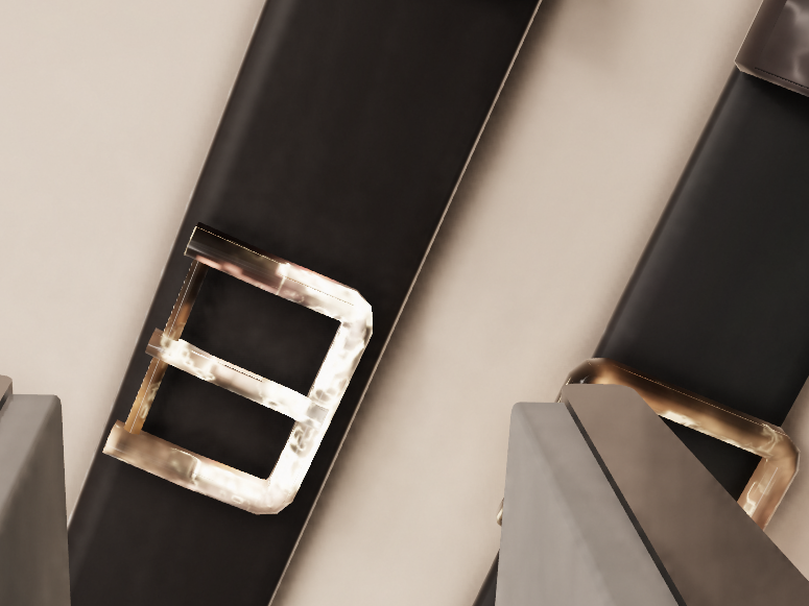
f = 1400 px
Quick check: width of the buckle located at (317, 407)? ~1.8 cm
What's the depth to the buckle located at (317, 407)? ~13.0 cm
